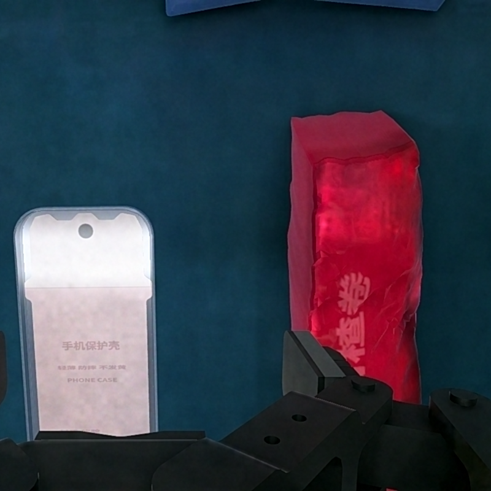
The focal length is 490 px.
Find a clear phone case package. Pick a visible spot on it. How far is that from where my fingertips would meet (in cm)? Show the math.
Where the fingertips would meet: pixel (145, 353), depth: about 15.8 cm
Clear phone case package: pixel (107, 358), depth: about 24.9 cm
Forward = object depth - fingertip depth = 24.9 - 15.8 = 9.1 cm
Right of the fingertips: about -2.6 cm
Down from the fingertips: about 2.2 cm
Total distance = sqrt(forward^2 + right^2 + down^2) = sqrt(9.1^2 + (-2.6)^2 + 2.2^2) = 9.7 cm
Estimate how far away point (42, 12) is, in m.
0.233
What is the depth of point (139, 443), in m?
0.086
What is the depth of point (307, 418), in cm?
8.3
